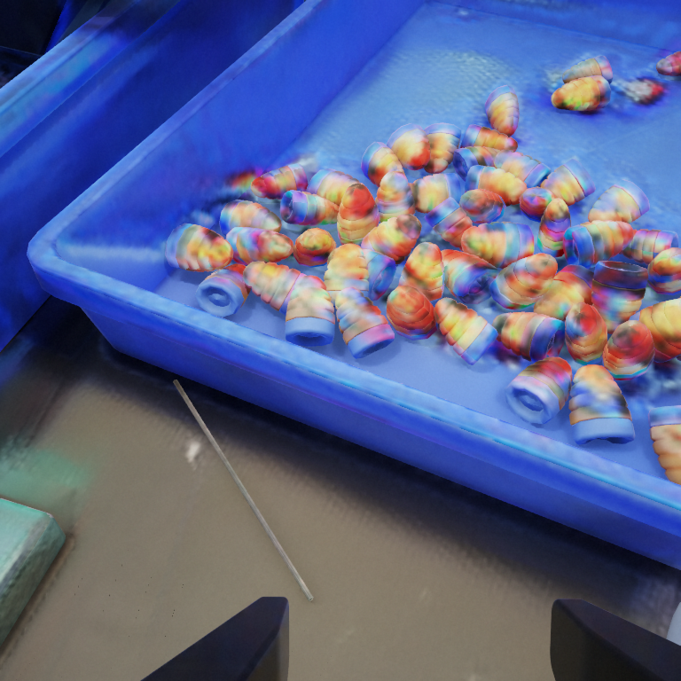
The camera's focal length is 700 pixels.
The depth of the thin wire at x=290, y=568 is 283 millimetres.
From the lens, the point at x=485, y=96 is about 528 millimetres away.
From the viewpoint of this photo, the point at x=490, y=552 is 290 millimetres away.
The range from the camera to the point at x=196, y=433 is 329 millimetres.
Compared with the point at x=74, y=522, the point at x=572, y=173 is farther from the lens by 126 millimetres.
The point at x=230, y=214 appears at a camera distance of 407 millimetres.
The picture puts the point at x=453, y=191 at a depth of 419 millimetres.
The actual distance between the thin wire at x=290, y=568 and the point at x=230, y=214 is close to 212 millimetres.
